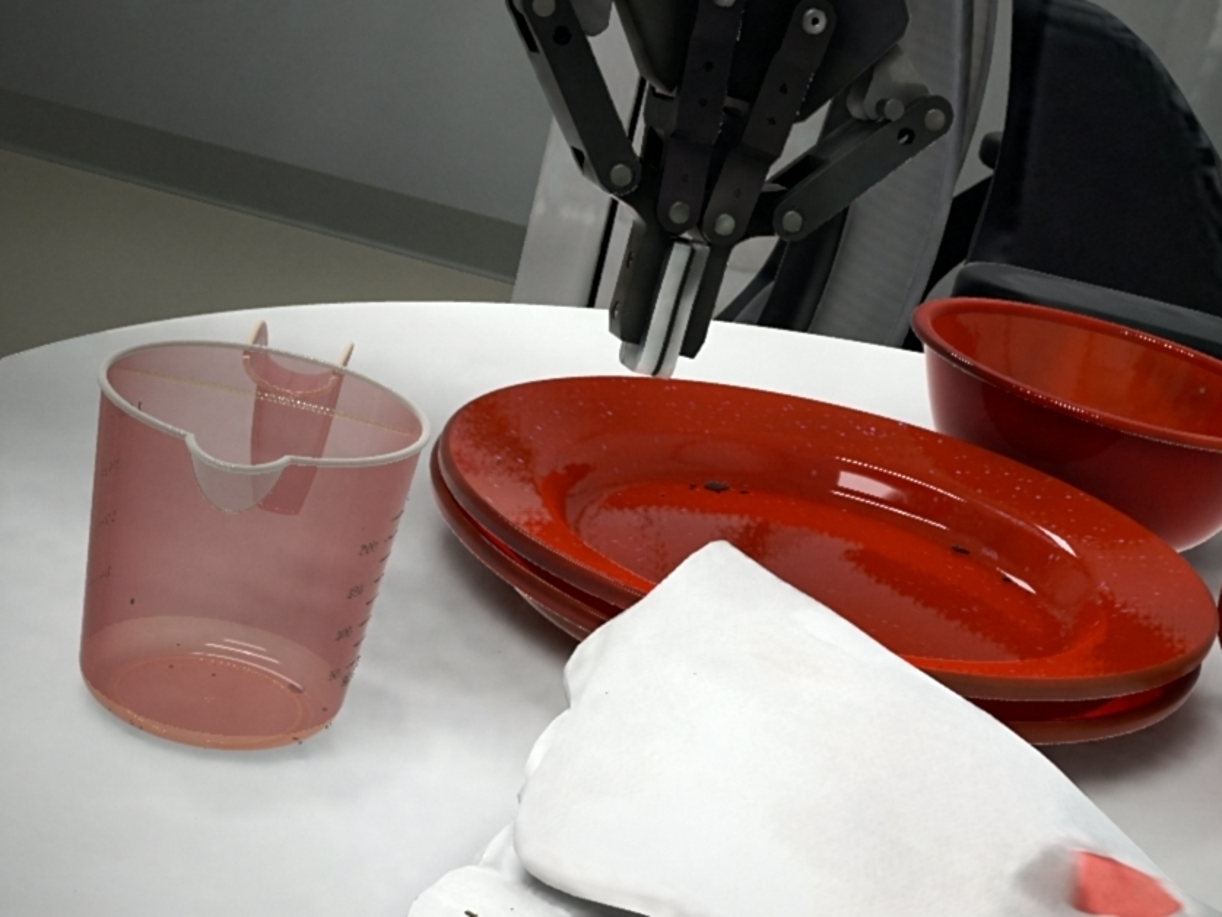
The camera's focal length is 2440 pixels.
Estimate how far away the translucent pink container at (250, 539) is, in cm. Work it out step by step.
True size: about 7.3 cm
Edge pixels: (90, 525), (392, 545)
Apparent size = sqrt((392 - 90)^2 + (545 - 525)^2) = 303 px
Distance = focal length * true size / apparent size = 2440 * 7.3 / 303 = 58.8 cm
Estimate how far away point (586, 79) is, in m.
0.625
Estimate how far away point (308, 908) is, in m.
0.550
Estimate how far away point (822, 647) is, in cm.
60.2
